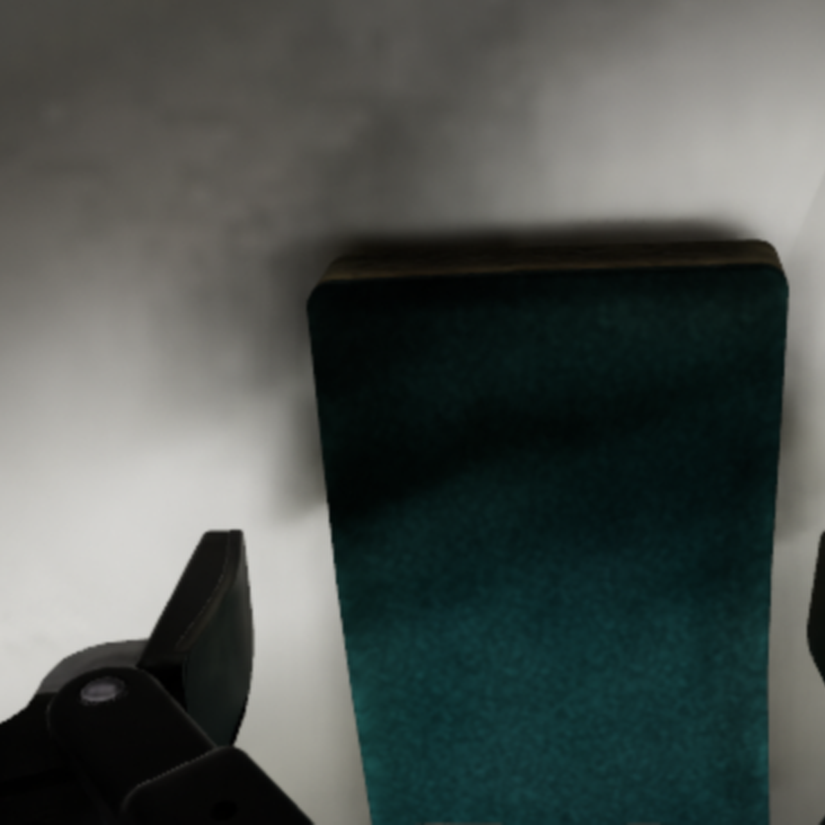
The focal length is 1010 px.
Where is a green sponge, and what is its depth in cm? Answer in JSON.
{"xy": [553, 542], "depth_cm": 15.8}
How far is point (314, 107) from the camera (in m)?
0.154
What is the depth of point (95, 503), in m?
0.176
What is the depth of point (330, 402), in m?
0.150
